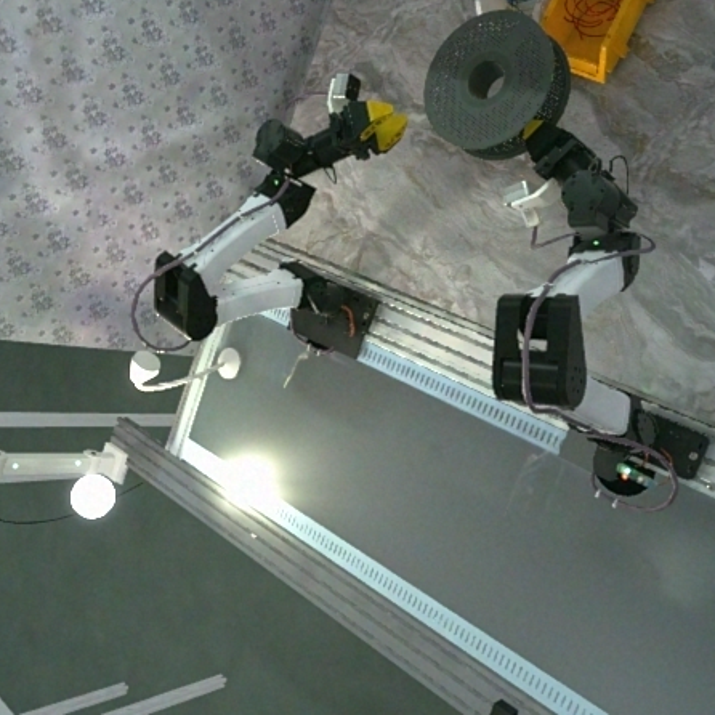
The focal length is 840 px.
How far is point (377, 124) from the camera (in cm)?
127.1
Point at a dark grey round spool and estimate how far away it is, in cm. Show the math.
Location: (499, 61)
Endpoints: (444, 139), (548, 35)
Size in the image = sqrt((548 - 444)**2 + (139 - 35)**2) = 147 px
Physical size ~ 19.5 cm
Distance = focal length * physical size / size in the image = 840 * 19.5 / 147 = 111.4 cm
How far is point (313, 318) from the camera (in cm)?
164.4
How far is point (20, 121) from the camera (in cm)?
136.0
